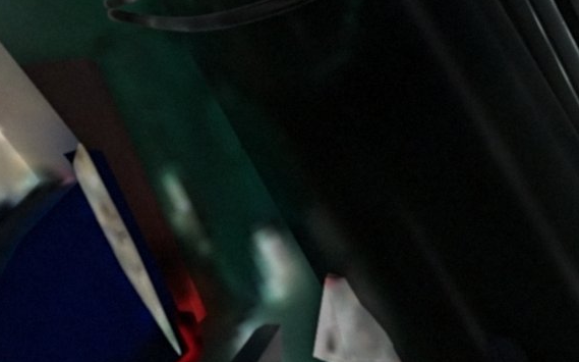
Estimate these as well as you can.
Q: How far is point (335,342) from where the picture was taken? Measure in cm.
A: Around 20.2 cm.
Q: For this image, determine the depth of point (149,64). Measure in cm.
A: Around 22.9 cm.
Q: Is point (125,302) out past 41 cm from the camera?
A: No.
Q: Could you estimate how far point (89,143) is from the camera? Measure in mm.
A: Around 230 mm.
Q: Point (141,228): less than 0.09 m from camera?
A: No.
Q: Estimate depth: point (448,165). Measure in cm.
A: Around 13.6 cm.
